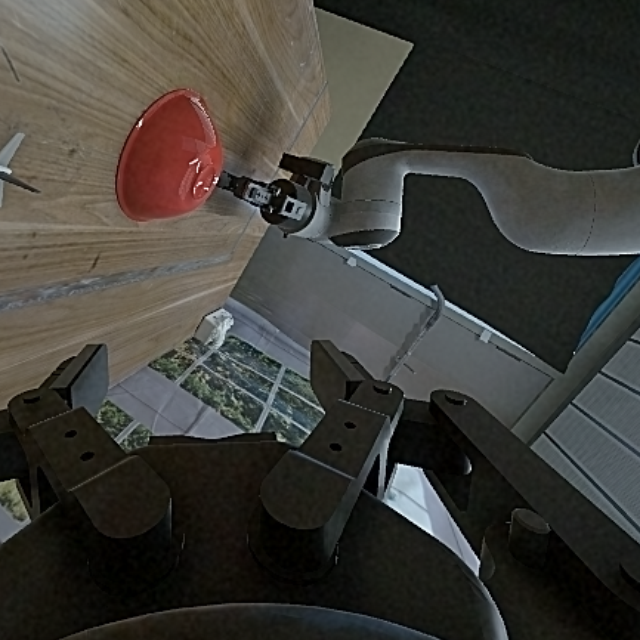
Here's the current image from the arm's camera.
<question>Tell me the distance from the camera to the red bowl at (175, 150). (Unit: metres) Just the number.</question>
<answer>0.289</answer>
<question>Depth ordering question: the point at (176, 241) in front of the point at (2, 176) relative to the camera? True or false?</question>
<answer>false</answer>
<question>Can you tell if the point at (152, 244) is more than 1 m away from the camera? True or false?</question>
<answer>false</answer>
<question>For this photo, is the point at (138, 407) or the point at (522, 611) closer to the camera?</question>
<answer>point at (522, 611)</answer>
